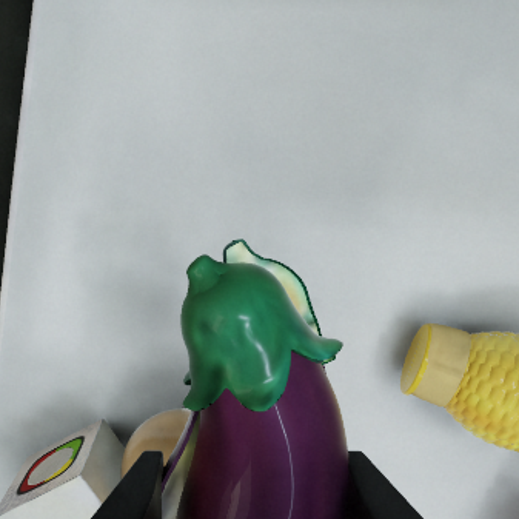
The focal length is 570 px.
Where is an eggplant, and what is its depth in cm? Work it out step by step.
Position in the image: (245, 470)
Opposite edges: (199, 433), (346, 437)
Apparent size = sqrt((346 - 199)**2 + (437 - 433)**2) = 147 px
Actual size ~ 2.9 cm
Depth = focal length * actual size / apparent size = 570 * 2.9 / 147 = 11.2 cm
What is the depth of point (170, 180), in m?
0.19
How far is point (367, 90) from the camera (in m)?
0.18
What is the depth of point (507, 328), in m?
0.20
